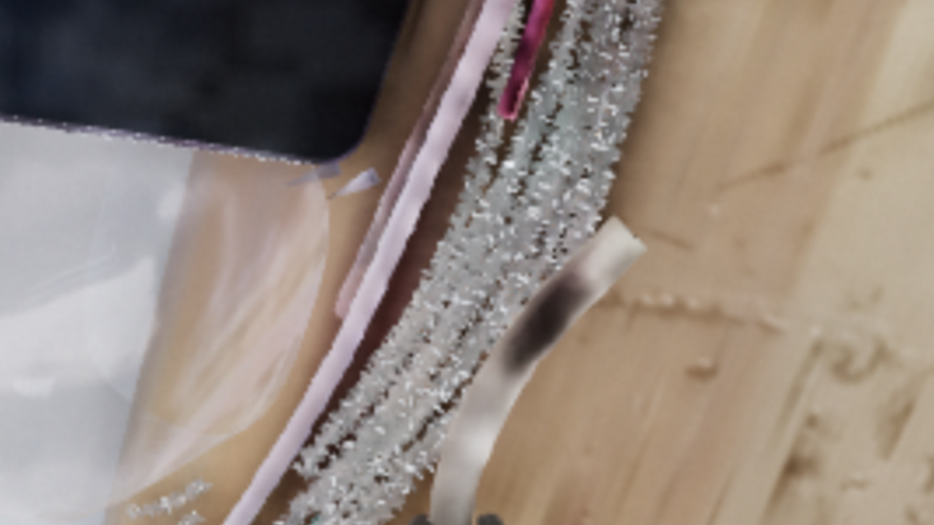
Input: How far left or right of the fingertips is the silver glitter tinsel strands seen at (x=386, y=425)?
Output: Something like 0.9 inches to the left.
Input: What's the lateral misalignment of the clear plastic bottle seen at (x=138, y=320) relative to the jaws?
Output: Should be 2.6 inches to the left.
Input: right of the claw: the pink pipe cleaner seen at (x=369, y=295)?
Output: No.
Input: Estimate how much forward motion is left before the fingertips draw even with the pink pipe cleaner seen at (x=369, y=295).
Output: The pink pipe cleaner seen at (x=369, y=295): 4.0 inches.
